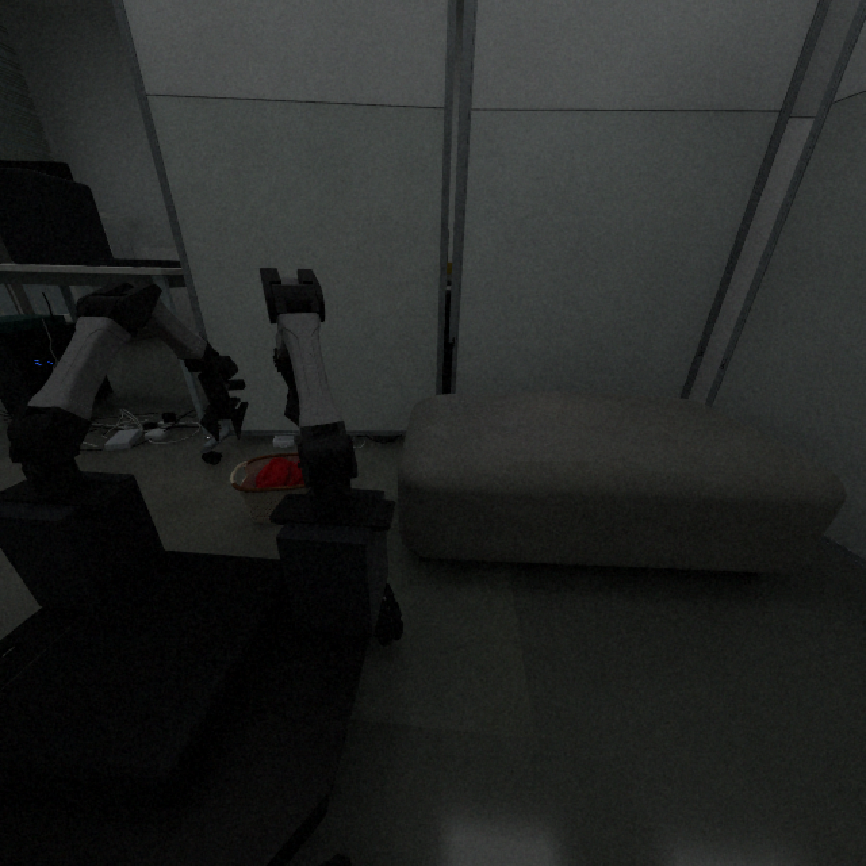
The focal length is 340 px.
> What's the real length of the upholstered seat, longest dimension in mm?
1003
> distance from camera to the upholstered seat in mm?
771
